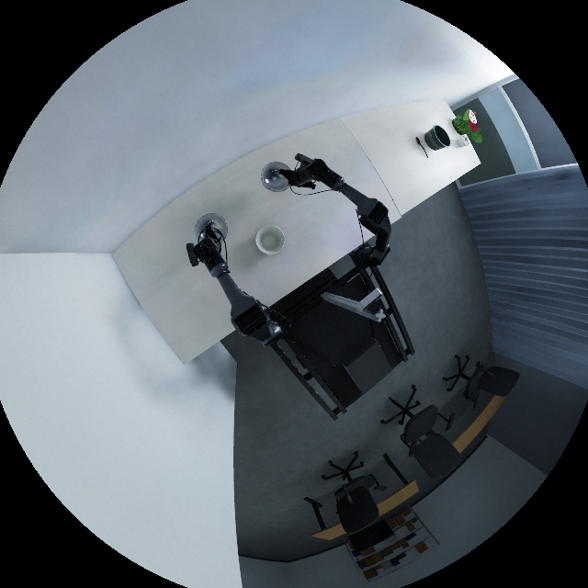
Q1. the depth at the pale green bowl at (x=273, y=240)?
a. 0.981 m
b. 1.647 m
A1. a

Q2. the depth at the pot at (x=441, y=138)?
a. 4.745 m
b. 2.237 m
c. 0.497 m
d. 1.055 m
A2. d

Q3. the depth at point (x=263, y=301)?
a. 1.016 m
b. 2.125 m
A3. a

